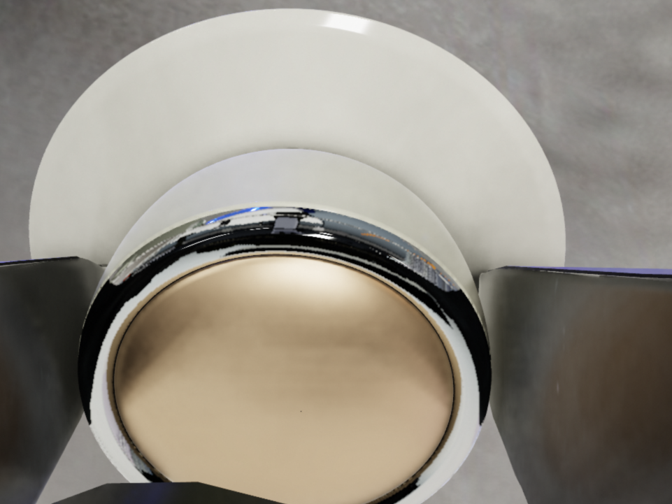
(1) Of the surface at (654, 444) and the surface at (459, 138), which sits deeper in the scene? Answer in JSON.
Solution: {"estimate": "surface at (459, 138)"}
(2) Does the surface at (577, 321) or the surface at (76, 240) sit farther from the camera? Answer in JSON.
Solution: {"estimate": "surface at (76, 240)"}
(3) Please tell me the depth of the surface at (94, 431) as seen from the camera. (in mm) Answer in JSON.
Solution: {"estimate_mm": 114}
